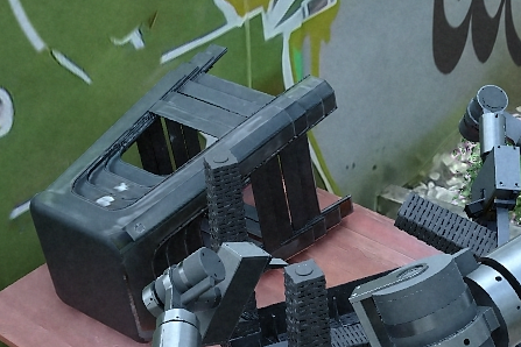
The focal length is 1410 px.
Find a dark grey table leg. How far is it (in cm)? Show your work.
Position in the image: (225, 176)
Edges: (207, 203), (243, 199)
Span in the image = √((243 - 207)² + (203 - 199)²) = 36 px
Physical span ≈ 6.8 cm
Depth = focal length · physical span / span in the image = 1410 · 6.8 / 36 = 266.3 cm
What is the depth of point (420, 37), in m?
4.208
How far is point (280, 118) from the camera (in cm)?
279.2
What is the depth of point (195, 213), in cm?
269.9
